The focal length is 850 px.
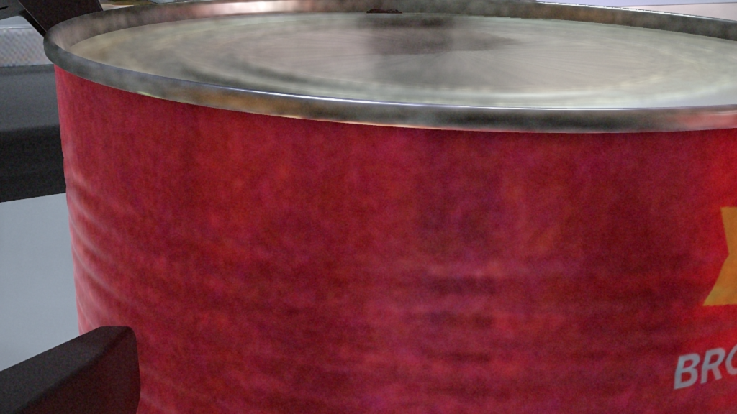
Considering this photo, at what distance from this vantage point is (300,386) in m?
0.12

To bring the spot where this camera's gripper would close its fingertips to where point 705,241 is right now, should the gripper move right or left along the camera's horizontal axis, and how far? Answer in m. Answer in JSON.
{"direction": "right", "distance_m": 0.033}

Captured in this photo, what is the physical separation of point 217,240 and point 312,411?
0.088 ft

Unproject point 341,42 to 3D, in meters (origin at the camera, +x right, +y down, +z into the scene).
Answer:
(-0.006, -0.035, 0.179)

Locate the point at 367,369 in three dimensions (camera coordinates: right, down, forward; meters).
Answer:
(0.000, 0.021, 0.111)

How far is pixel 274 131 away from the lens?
10.5 cm

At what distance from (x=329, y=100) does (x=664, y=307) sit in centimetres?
5.1

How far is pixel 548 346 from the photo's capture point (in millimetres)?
109

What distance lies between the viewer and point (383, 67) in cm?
15.0

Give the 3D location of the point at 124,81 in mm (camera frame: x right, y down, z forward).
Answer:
(-33, -17, 115)

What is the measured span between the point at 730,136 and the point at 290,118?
0.179ft

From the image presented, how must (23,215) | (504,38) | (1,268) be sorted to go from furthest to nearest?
1. (23,215)
2. (1,268)
3. (504,38)

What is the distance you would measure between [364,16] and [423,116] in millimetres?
138

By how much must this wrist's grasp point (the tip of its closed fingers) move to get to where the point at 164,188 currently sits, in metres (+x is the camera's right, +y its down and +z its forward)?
(-0.039, -0.023, 0.006)

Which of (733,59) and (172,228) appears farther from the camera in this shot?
(733,59)

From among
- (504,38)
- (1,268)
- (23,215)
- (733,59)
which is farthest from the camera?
(23,215)

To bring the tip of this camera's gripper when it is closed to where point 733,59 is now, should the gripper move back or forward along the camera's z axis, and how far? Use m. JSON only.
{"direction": "forward", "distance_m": 0.057}

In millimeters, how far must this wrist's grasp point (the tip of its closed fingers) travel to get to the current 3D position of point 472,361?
3

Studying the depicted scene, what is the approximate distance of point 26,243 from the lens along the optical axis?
0.36 metres

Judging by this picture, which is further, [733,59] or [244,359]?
[733,59]

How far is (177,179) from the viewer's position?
11.5 centimetres

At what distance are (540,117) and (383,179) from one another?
0.02m

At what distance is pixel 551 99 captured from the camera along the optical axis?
127 millimetres

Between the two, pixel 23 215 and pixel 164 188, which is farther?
pixel 23 215

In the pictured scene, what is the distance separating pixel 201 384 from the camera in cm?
12.3

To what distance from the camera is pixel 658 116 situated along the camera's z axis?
0.326ft
